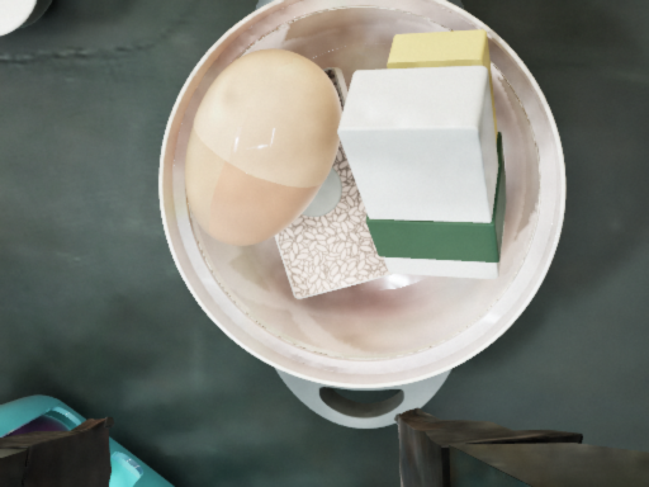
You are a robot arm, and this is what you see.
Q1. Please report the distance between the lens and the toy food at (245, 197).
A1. I'd estimate 7.9 inches.

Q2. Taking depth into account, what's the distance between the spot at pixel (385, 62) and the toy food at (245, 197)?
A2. Approximately 3.2 inches.

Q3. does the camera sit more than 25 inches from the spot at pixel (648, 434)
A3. no

